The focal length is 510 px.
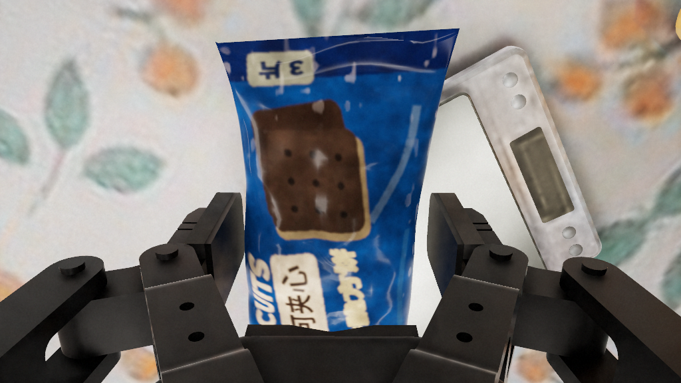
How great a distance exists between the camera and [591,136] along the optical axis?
0.210 m

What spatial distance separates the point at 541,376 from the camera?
256 millimetres

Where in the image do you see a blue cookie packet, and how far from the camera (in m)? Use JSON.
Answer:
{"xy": [300, 132], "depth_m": 0.134}

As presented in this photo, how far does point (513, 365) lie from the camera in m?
0.253

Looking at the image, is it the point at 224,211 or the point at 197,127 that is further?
the point at 197,127

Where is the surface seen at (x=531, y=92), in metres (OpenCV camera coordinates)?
(0.073, -0.038, 0.193)

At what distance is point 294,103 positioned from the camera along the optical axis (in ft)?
0.436

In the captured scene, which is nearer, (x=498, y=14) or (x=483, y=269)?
(x=483, y=269)

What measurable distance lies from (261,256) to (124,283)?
41 millimetres

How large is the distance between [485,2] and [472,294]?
0.139 metres

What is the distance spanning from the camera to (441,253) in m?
0.139

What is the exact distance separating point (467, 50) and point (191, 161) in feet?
0.399

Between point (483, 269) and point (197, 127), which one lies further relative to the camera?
point (197, 127)

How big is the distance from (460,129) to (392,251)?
70mm

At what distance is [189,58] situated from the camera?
0.199 metres

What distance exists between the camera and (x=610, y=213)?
22.3cm

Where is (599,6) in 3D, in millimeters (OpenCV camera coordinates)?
(98, -70, 192)

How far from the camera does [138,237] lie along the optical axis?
22.7 cm
